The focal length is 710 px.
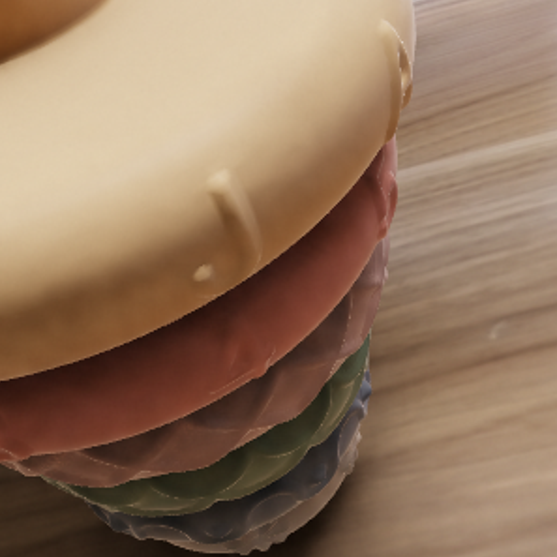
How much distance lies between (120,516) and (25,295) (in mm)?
69

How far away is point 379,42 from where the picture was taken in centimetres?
7.3

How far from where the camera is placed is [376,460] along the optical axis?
14.3cm

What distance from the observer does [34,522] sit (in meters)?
0.153

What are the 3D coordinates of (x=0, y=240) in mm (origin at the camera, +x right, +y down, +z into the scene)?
(-22, -3, 60)

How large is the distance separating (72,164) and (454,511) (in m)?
0.100

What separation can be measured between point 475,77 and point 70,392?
0.657 feet

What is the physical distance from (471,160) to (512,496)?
0.354 ft

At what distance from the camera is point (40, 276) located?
0.060 meters

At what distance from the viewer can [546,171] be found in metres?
0.194

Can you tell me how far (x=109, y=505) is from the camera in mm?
105

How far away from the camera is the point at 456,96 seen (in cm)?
23.2

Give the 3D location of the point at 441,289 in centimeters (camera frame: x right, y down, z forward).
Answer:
(4.0, 0.3, 17.3)

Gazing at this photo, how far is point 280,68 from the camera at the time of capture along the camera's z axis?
6.7 centimetres

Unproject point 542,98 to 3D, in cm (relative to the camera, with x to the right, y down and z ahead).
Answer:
(8.0, -5.4, 21.9)

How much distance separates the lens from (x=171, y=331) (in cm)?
7.3
